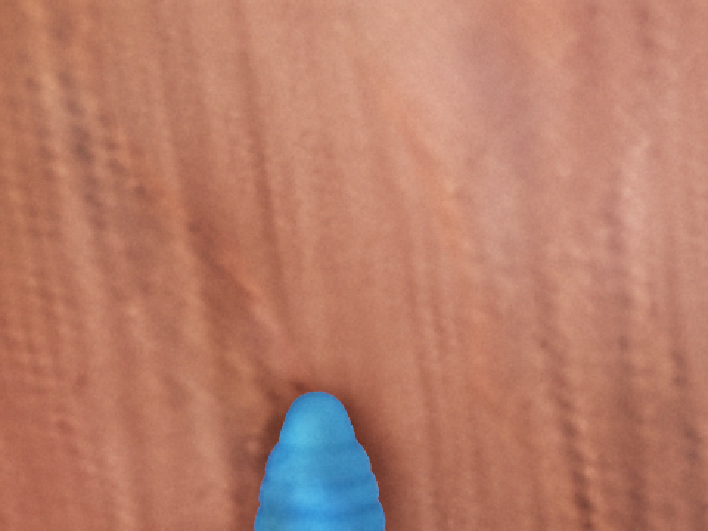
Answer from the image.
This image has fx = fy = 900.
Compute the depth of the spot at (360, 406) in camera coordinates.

The picture puts the spot at (360, 406) at a depth of 6.2 inches.

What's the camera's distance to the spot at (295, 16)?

The distance between the camera and the spot at (295, 16) comes out to 5.9 inches.

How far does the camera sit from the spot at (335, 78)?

The range from the camera to the spot at (335, 78) is 5.9 inches.

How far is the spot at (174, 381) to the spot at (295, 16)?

Straight-line distance, the spot at (174, 381) to the spot at (295, 16): 2.6 inches.

